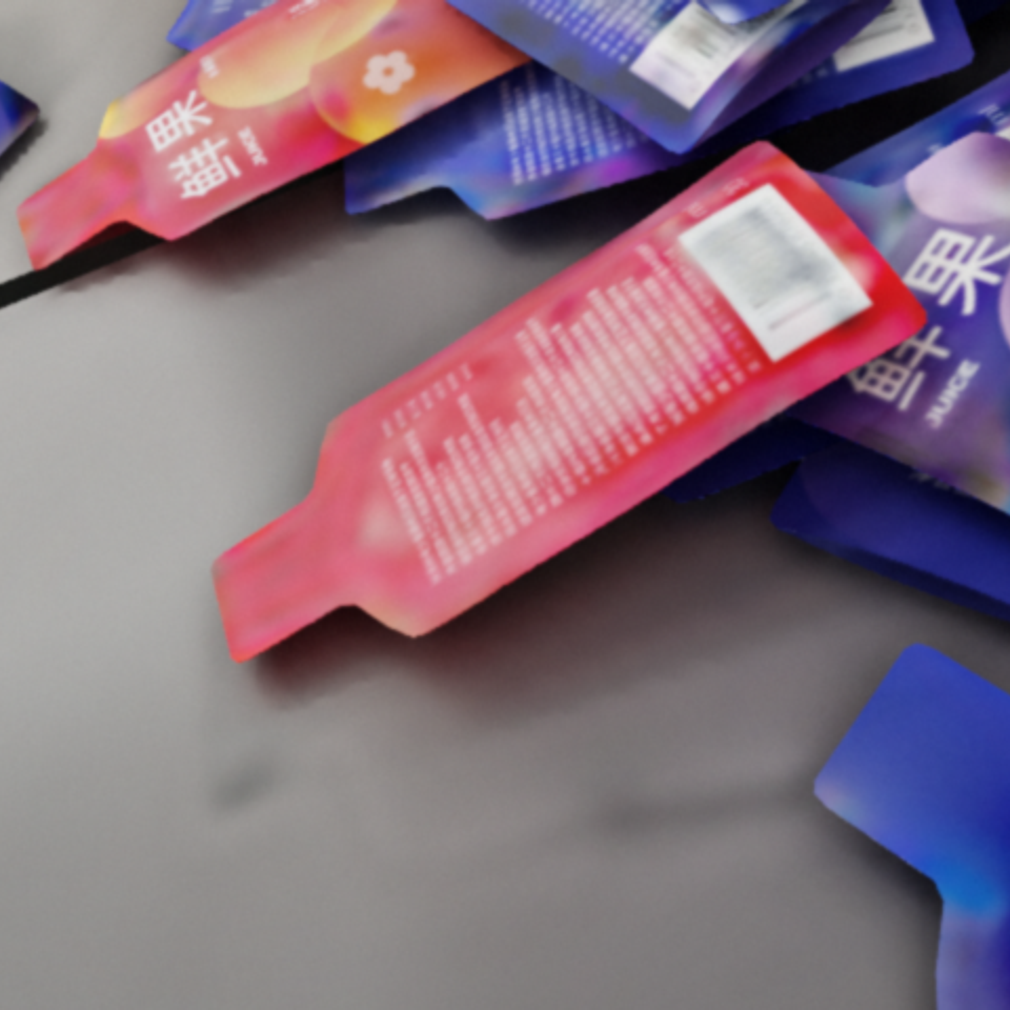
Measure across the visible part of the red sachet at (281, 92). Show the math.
Physical size ≈ 11.7 cm
Edge pixels: (19, 224), (454, 7)
Apparent size = √((454 − 19)² + (224 − 7)²) = 486 px
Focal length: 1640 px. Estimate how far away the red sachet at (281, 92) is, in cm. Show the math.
Depth = focal length × physical size / apparent size = 1640 × 11.7 / 486 = 39.5 cm
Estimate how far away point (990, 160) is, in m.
0.300
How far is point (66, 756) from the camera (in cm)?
30.9
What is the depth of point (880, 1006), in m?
0.246
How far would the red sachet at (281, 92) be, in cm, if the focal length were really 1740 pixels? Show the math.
Depth = focal length × physical size / apparent size = 1740 × 11.7 / 486 = 41.9 cm
